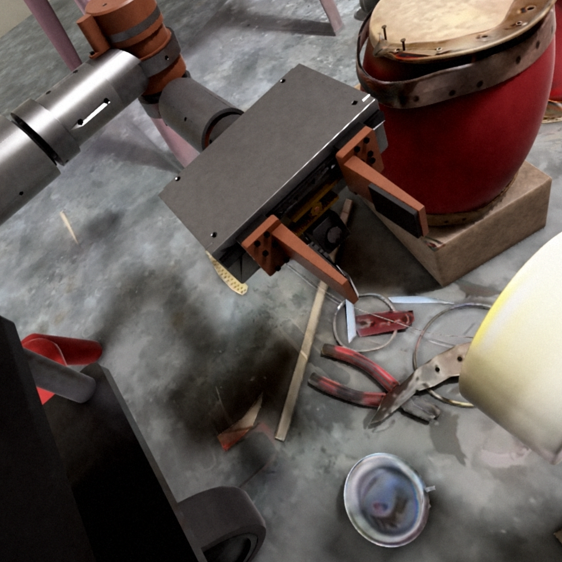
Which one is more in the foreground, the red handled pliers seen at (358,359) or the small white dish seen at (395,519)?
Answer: the small white dish
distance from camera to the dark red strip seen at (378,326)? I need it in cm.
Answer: 56.6 cm
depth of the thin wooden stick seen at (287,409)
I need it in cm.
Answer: 54.9 cm
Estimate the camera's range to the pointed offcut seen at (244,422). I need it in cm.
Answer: 56.4 cm
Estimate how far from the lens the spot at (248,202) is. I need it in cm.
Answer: 26.1 cm
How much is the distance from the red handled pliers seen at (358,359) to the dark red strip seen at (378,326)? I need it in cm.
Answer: 5.7 cm
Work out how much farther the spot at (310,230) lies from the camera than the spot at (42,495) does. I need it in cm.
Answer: 11.3 cm
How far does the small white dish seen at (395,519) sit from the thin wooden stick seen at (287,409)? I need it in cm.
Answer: 17.7 cm
